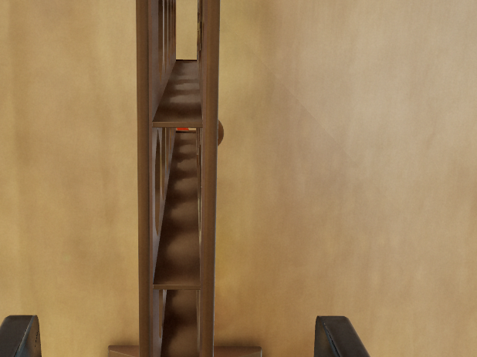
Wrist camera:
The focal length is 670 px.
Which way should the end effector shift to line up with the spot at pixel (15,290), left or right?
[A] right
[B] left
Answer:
B
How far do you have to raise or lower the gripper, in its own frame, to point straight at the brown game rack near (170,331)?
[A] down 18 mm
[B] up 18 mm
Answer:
A
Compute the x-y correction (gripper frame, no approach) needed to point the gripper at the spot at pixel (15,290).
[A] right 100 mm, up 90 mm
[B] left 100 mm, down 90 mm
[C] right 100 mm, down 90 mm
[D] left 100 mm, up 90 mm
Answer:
B
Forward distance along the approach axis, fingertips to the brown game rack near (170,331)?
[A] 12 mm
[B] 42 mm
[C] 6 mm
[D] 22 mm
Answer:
B
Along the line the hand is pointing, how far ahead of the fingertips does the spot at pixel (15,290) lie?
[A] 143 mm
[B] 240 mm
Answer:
B
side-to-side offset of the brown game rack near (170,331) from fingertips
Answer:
left 2 mm
